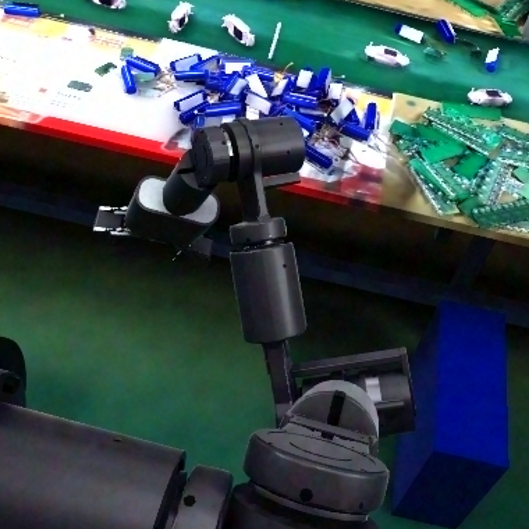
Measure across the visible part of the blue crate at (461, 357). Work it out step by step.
Actual size ≈ 49.2 cm
Edges: (441, 525), (476, 307)
Size in pixels = √((476 − 441)² + (525 − 307)²) = 221 px
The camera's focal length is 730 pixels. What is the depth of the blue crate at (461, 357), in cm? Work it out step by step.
Distance from the camera = focal length × actual size ÷ size in pixels = 730 × 49.2 ÷ 221 = 162.5 cm
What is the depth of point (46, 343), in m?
1.798
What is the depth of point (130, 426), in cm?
169.1
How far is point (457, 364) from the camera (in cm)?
154.9
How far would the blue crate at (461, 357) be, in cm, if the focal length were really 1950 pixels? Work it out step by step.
Distance from the camera = focal length × actual size ÷ size in pixels = 1950 × 49.2 ÷ 221 = 434.1 cm
